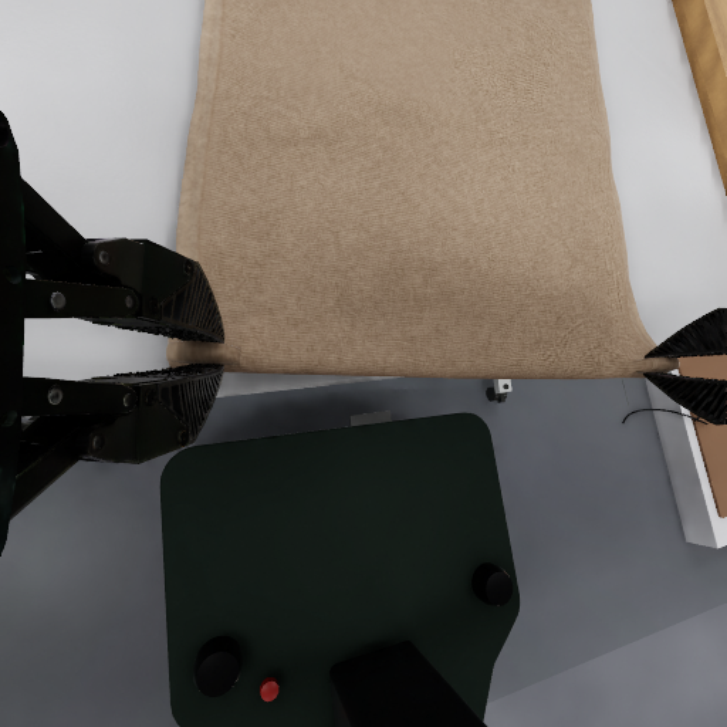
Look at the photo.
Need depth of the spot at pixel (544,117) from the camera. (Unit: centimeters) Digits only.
32

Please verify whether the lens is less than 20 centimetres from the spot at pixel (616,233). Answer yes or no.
No.

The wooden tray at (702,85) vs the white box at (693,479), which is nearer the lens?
wooden tray

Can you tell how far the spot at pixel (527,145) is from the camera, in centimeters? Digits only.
31

